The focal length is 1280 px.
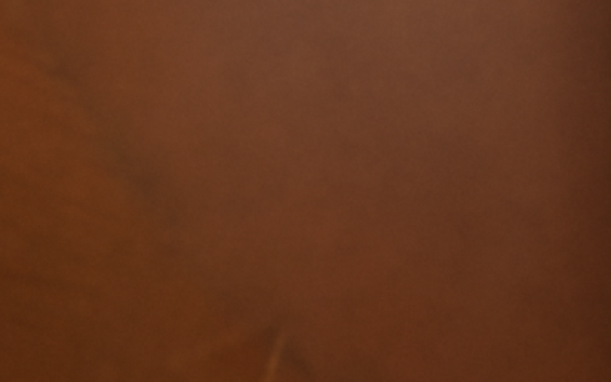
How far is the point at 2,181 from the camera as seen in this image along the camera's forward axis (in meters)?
1.108

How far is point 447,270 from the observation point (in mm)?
1076

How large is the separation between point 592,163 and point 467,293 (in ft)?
0.506

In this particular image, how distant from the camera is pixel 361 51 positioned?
3.604 ft

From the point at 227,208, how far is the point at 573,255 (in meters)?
0.296

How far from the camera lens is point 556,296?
106.8 cm

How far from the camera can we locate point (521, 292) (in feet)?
3.510

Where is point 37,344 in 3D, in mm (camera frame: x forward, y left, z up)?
(1093, 225, -129)

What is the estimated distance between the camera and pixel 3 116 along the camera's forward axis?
1114 millimetres

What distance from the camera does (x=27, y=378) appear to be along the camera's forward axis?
109.1 centimetres

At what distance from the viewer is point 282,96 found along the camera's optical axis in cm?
109.9

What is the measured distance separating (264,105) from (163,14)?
0.120 meters

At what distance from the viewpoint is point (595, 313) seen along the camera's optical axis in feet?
3.492

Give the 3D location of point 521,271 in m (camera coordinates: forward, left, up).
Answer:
(1.072, -0.182, -0.068)

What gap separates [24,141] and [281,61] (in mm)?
230

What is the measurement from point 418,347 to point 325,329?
8.0 cm

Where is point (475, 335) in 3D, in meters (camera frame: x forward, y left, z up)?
(1.069, -0.143, -0.122)

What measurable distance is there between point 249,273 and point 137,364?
12.1 cm
